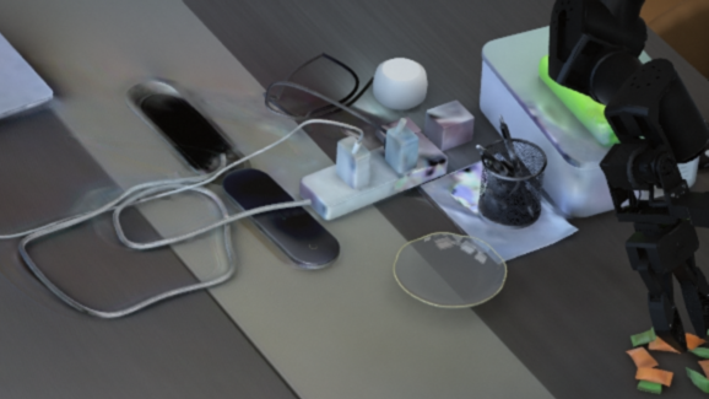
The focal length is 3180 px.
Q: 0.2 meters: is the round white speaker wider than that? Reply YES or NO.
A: NO
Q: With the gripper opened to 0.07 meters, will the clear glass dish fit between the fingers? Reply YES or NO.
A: NO
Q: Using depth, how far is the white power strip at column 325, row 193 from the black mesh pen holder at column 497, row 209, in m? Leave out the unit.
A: 0.24
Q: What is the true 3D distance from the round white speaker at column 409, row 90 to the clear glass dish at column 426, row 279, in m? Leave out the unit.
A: 0.38
